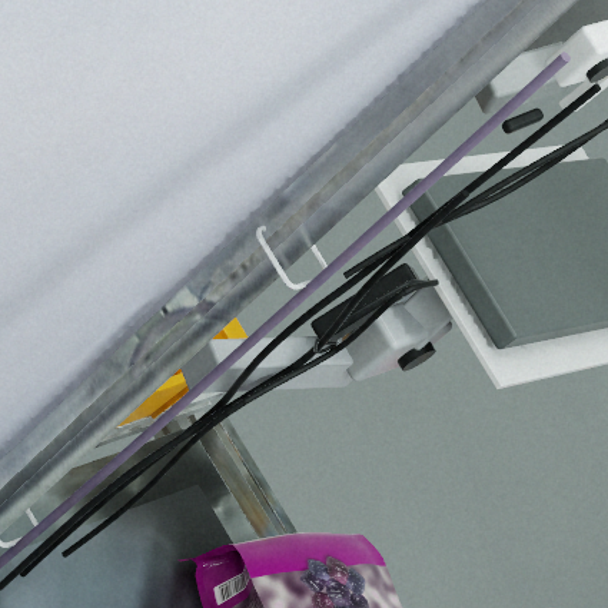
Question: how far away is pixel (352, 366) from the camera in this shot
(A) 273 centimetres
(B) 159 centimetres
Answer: (A)

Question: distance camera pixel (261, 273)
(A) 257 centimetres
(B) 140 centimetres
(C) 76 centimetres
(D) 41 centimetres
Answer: (A)

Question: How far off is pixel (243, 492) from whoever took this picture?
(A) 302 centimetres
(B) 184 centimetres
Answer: (A)

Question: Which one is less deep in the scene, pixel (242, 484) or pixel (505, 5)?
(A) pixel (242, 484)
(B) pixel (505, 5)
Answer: (B)

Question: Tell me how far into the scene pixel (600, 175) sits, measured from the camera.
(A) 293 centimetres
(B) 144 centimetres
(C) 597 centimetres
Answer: (A)

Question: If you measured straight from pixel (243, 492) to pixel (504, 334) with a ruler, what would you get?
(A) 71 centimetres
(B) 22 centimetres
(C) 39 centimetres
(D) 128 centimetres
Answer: (C)

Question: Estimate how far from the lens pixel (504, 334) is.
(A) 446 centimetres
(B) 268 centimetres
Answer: (B)

